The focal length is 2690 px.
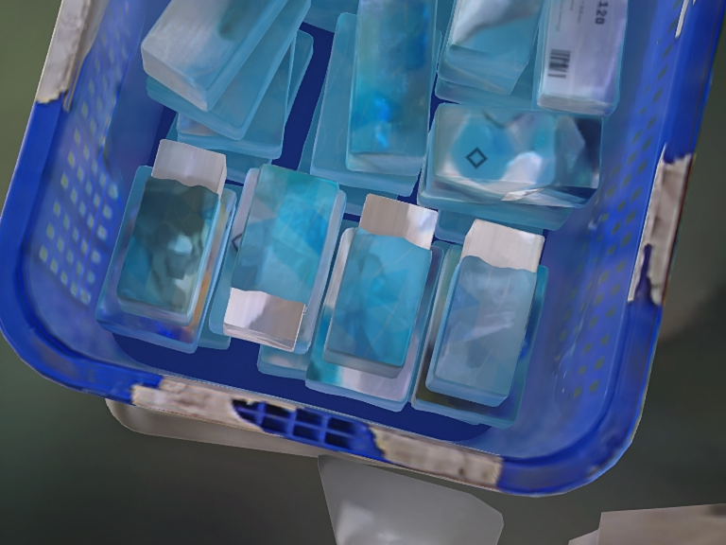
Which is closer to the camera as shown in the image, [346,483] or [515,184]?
[515,184]

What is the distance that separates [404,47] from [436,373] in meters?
0.27

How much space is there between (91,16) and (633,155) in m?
0.46

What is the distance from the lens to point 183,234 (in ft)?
7.25

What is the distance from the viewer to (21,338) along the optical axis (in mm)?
2009

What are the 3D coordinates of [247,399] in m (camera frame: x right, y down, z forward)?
(-0.086, 0.095, 2.008)

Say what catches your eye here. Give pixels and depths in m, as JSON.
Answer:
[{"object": "blue tissue packet", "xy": [270, 243], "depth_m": 2.211}]

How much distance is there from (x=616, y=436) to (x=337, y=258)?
38.7 centimetres

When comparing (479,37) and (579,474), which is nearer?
(579,474)

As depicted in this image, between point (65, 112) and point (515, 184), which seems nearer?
point (65, 112)

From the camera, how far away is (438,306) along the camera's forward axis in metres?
2.30

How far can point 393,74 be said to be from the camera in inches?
88.04

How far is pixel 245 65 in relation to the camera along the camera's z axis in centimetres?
227.2

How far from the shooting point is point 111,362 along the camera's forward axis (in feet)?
6.61

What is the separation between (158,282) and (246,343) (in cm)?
24.1

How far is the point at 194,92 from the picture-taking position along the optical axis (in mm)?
2205

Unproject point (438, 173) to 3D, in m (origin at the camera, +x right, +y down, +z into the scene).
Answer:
(0.062, -0.081, 2.207)

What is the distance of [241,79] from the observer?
7.446 feet
